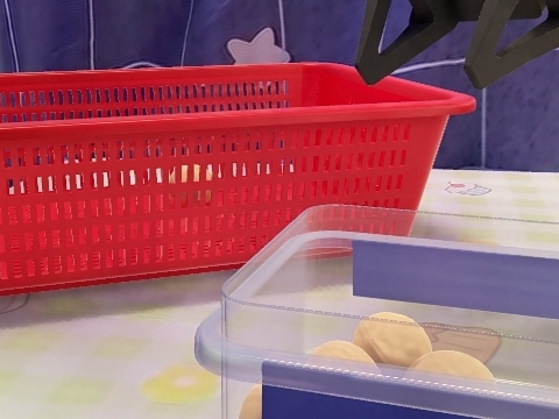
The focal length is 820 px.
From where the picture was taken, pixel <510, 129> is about 31.5 inches away.
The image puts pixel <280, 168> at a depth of 28.6 inches.
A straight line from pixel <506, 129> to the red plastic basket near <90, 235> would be 18.7 inches long.
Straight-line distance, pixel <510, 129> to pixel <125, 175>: 18.2 inches.
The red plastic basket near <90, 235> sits 18.7 inches from the camera.
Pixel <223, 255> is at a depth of 20.1 inches.
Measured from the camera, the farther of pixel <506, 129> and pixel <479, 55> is pixel <506, 129>.
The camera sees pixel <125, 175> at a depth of 18.3 inches.
